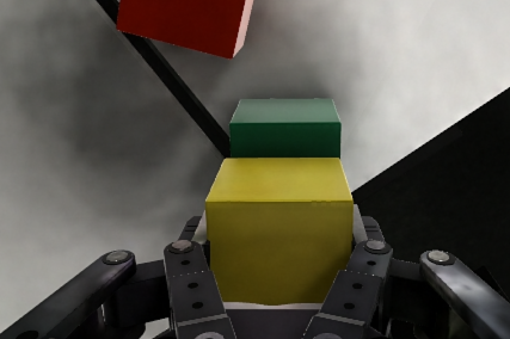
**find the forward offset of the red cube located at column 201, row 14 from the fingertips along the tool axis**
Around 2.1 cm to go.

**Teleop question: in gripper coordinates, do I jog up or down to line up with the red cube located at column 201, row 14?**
The gripper should go up.

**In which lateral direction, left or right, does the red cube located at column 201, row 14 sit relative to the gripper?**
Going by the photo, left.

